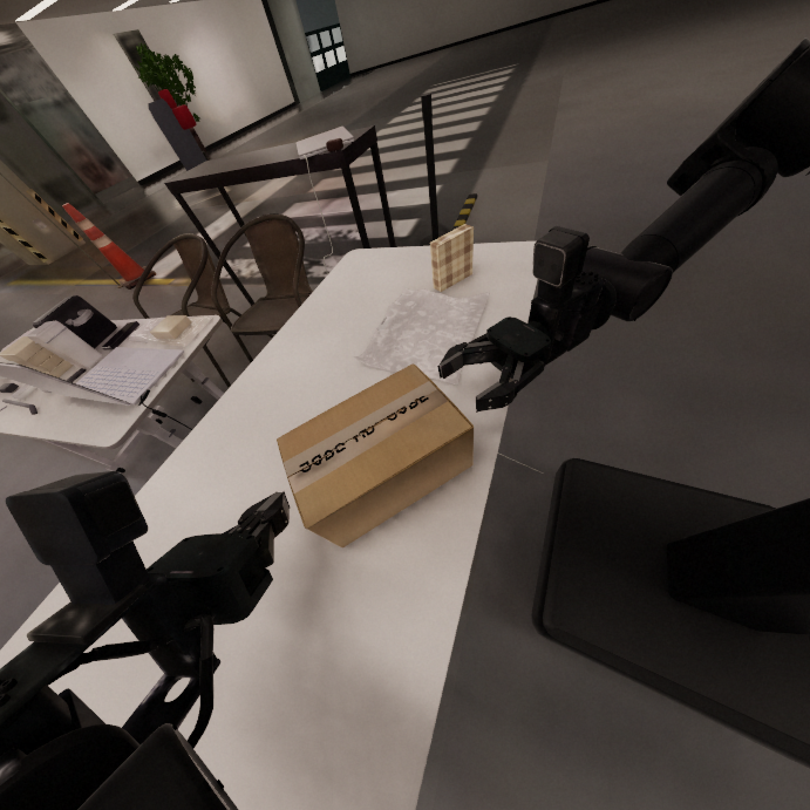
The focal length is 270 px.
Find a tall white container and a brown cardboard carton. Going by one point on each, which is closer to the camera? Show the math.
Tall white container: pixel (46, 335), depth ~ 90.5 cm
Brown cardboard carton: pixel (358, 458), depth ~ 31.8 cm
Comparison: 31.8 < 90.5
Closer to the camera: brown cardboard carton
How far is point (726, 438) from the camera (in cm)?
110.1
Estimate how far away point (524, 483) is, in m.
1.157
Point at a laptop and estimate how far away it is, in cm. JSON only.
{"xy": [107, 381], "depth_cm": 91.6}
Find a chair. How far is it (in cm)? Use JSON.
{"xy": [280, 230], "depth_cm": 147.3}
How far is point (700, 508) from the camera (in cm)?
79.0
